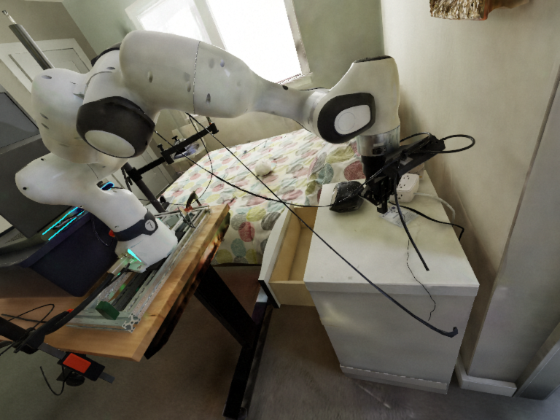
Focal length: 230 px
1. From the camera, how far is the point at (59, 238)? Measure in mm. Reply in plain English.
That's 709 millimeters.
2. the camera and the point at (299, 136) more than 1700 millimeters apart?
yep
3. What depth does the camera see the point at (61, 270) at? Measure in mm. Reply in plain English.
It's roughly 712 millimeters from the lens.
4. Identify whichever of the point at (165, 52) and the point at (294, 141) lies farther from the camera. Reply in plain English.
the point at (294, 141)
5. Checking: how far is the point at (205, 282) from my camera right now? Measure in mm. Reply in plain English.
Maybe 814 millimeters.
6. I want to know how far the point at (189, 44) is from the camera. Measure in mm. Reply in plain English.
Roughly 329 millimeters.
